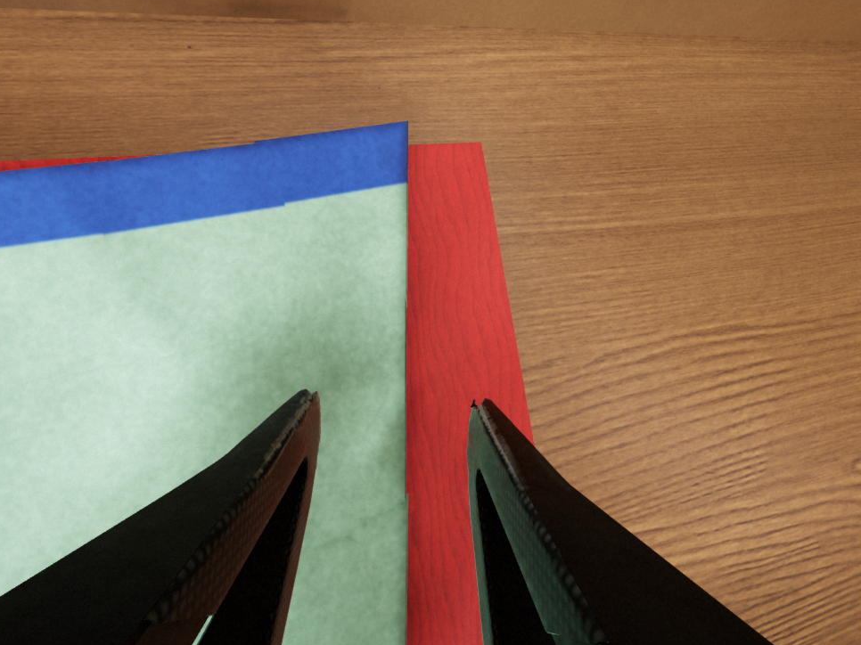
the surface at (329,96) distance along gripper axis (inches): 9.0
pre-approach TCP alignment for the surface at (688,40) (inches; count right and down as positive): [9.2, -3.6]
the surface at (688,40) depth along approach from the fingertips (inches): 13.4
fingertip-to-surface at (329,96) lateral offset (inches; count right as positive): -2.0
vertical aim offset for the surface at (329,96), gripper frame (inches; count down as positive): -2.2
